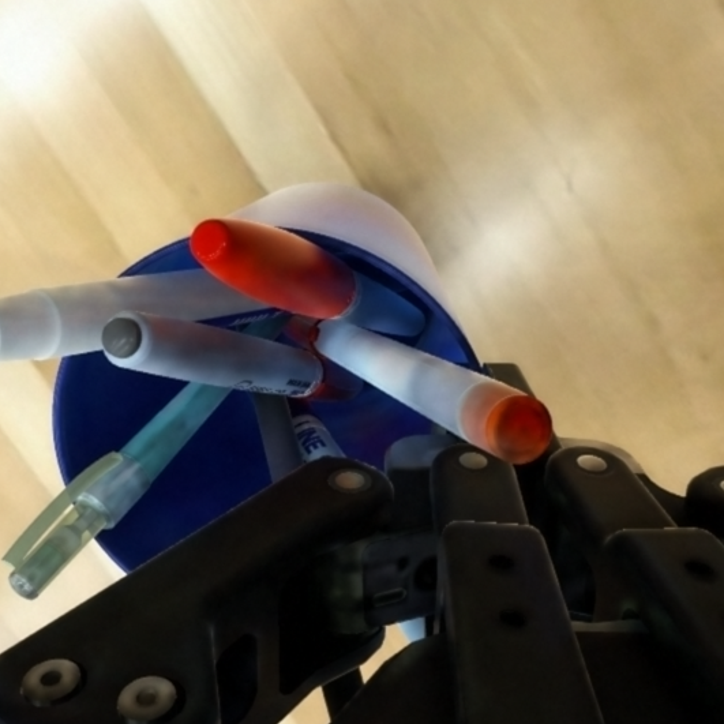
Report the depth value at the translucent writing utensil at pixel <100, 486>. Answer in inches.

I'd say 6.0 in.

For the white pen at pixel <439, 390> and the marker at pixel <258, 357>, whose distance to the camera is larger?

The more distant is the marker.

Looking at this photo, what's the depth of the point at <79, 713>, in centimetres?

Close to 7.7 cm.

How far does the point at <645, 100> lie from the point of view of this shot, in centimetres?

Looks like 24.6 cm.

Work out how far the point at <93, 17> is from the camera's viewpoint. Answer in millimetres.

249 mm or so.

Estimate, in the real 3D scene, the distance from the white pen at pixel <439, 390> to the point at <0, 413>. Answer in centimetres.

Straight line: 23.7 cm.

